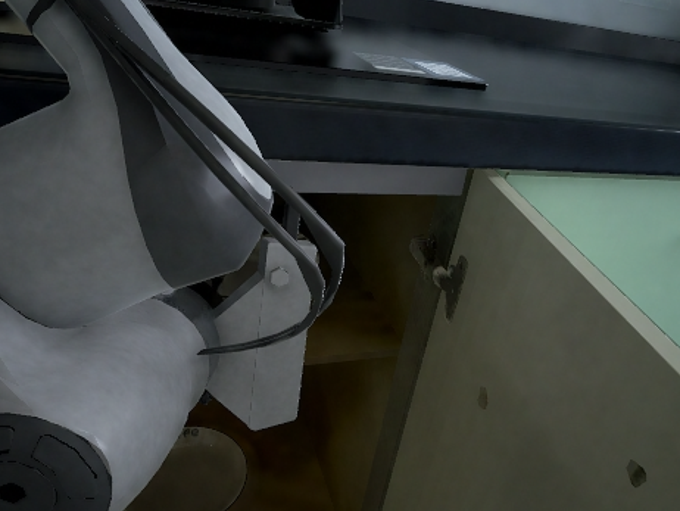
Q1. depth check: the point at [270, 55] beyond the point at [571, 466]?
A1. Yes

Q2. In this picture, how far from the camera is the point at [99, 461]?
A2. 20.5cm

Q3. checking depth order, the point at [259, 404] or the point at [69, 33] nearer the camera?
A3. The point at [69, 33]

